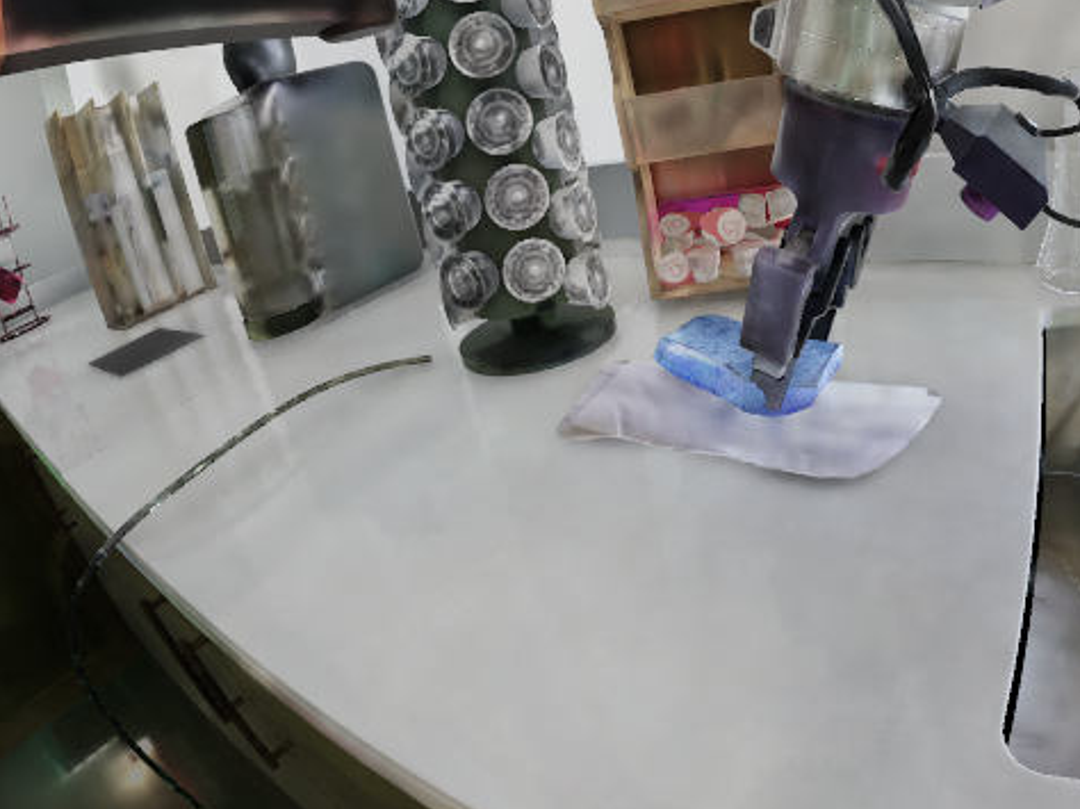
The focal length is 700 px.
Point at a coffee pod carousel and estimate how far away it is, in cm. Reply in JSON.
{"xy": [472, 30], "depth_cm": 47.3}
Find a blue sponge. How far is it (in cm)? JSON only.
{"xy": [677, 352], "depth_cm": 41.9}
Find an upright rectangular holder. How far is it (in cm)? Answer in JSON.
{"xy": [80, 131], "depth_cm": 114.0}
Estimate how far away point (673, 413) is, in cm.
45.3
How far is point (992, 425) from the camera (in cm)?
36.1
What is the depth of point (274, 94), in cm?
77.4
